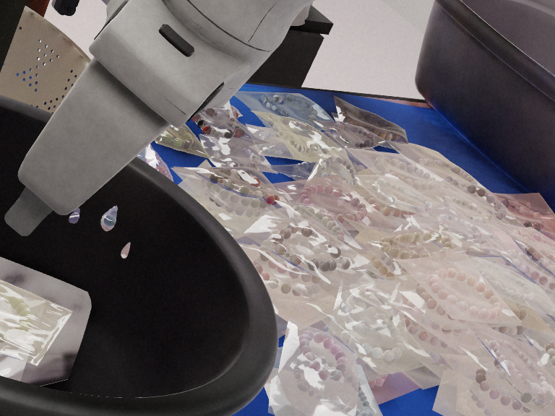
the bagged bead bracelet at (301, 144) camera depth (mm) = 1427
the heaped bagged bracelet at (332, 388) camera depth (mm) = 1026
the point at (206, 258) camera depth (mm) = 1001
